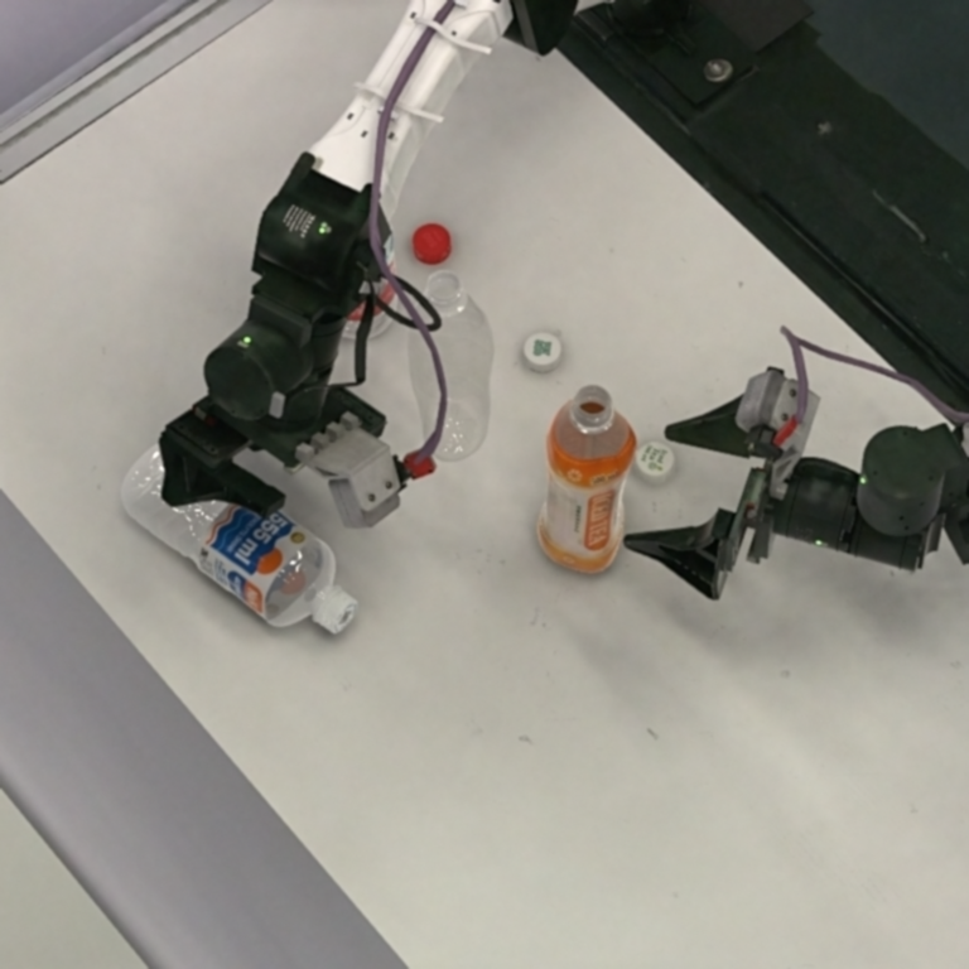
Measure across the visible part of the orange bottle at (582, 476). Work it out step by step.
Physical span ≈ 5.7 cm
Edges: (547, 470), (624, 484)
Span in the image = √((624 − 547)² + (484 − 470)²) = 78 px
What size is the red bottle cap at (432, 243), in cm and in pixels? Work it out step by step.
Physical span ≈ 3.3 cm
Edges: (432, 223), (432, 264)
Span in the image = 264 − 223 = 41 px
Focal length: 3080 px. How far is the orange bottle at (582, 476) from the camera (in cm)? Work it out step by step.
Depth = focal length × physical span ÷ span in the image = 3080 × 5.7 ÷ 78 = 225.1 cm
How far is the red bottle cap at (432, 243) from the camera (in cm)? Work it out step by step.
Depth = focal length × physical span ÷ span in the image = 3080 × 3.3 ÷ 41 = 247.9 cm
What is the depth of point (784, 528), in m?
2.168
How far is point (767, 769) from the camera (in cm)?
226.1
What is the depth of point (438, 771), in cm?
226.9
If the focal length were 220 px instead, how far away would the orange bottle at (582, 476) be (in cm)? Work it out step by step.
Depth = focal length × physical span ÷ span in the image = 220 × 5.7 ÷ 78 = 16.1 cm
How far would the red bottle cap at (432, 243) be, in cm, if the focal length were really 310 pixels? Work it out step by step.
Depth = focal length × physical span ÷ span in the image = 310 × 3.3 ÷ 41 = 25.0 cm
